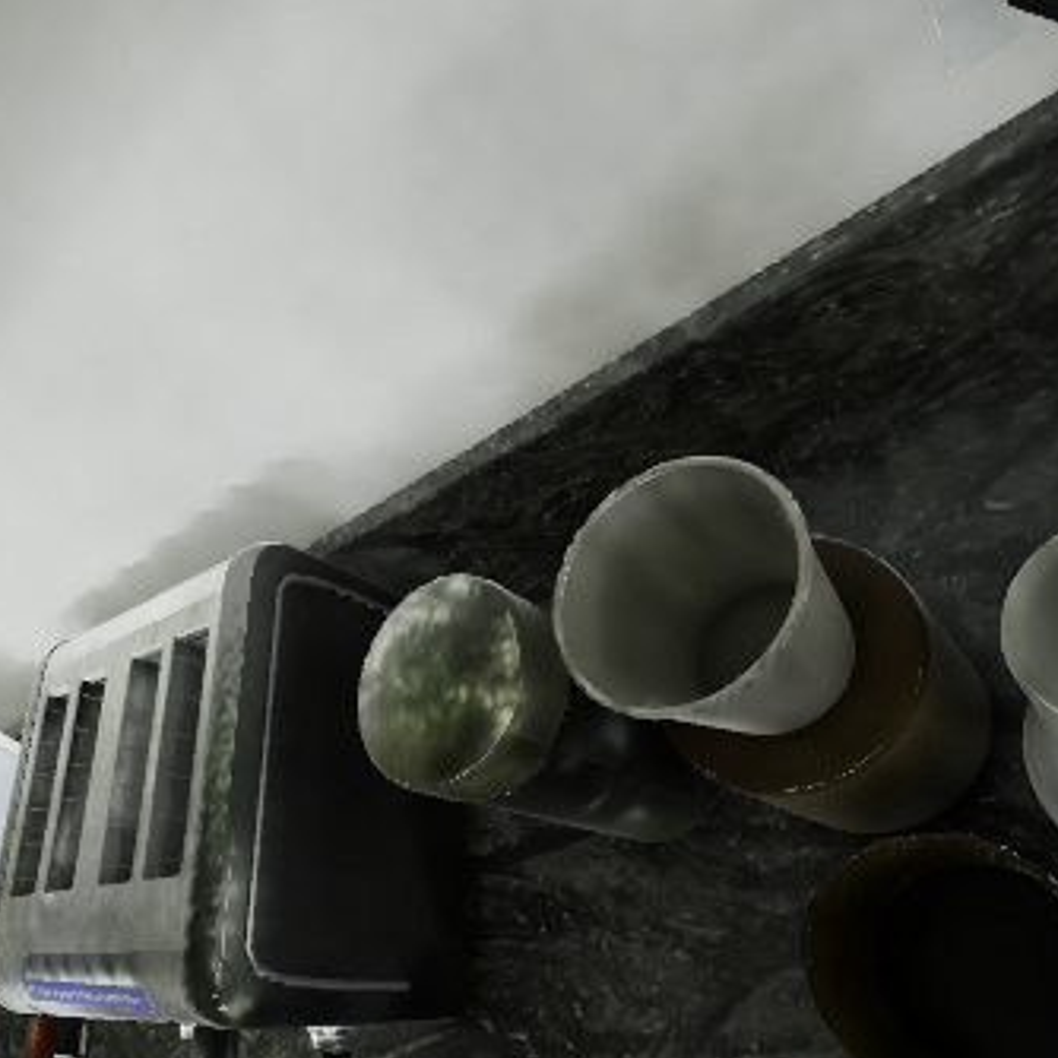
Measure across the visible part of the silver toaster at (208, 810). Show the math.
Real size ≈ 31.0 cm
Opposite edges: (6, 810), (465, 810)
Size in the image = 465 - 6 = 459 px
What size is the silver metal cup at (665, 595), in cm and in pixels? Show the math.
Real size ≈ 9.2 cm
Opposite edges: (555, 595), (839, 595)
Size in the image = 839 - 555 = 284 px
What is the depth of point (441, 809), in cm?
53.0
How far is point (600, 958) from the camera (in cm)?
46.6
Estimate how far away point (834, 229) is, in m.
0.38
